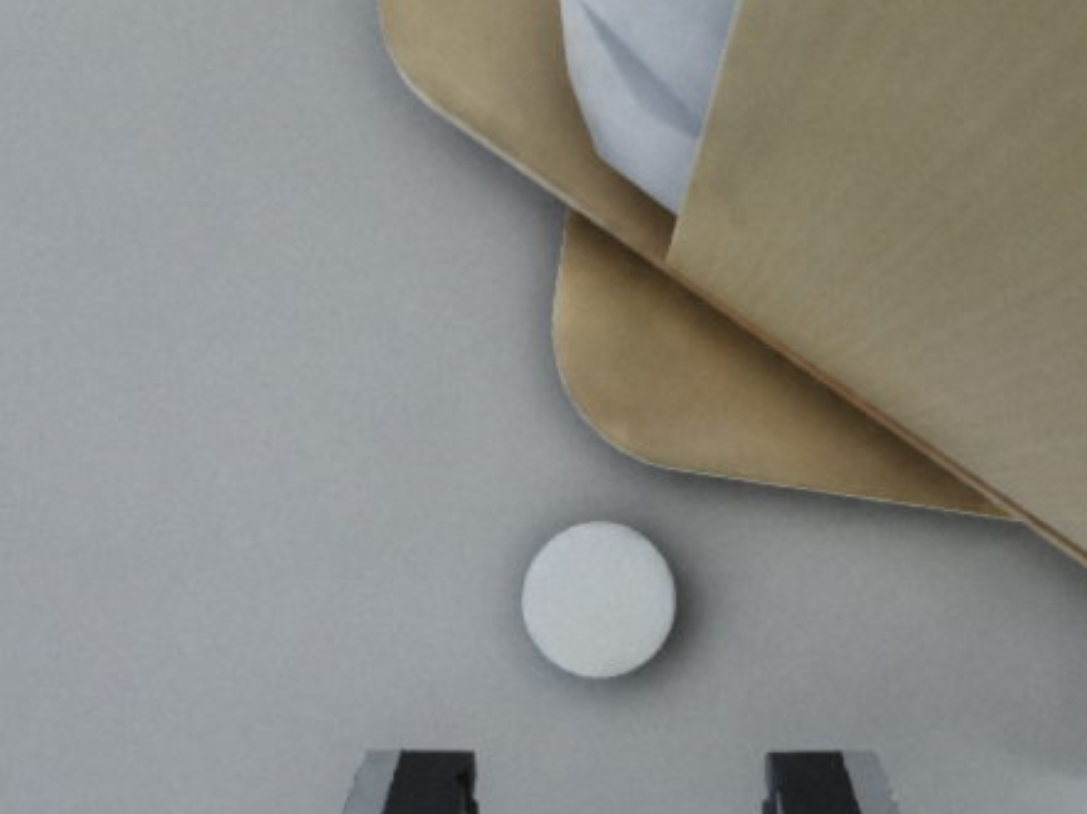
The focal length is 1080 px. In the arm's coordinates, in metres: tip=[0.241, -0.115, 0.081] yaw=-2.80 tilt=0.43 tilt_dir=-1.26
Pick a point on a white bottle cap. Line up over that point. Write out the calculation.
White bottle cap: at (616, 601)
Going straight down, the gripper lands at: (614, 709)
Offset right in the image ≈ 0.000 m
Offset up in the image ≈ 0.022 m
Image right, in the arm's axes = (cos(yaw), sin(yaw)) = (cos(-2.80), sin(-2.80)) = (-0.942, -0.335)
Image up, in the arm's axes = (-sin(yaw), cos(yaw)) = (0.335, -0.942)
Move = offset right × image right + offset up × image up = 0.000 × (-0.942, -0.335) + 0.022 × (0.335, -0.942) = (0.007, -0.021) m
Target = tip + move = (0.241, -0.115) + (0.007, -0.021) = (0.248, -0.136) m
Distance to move = √(0.007² + (-0.021)²) = 0.022 m
Lined up already (within 0.02 m)? 0.022 ≥ 0.02, so no
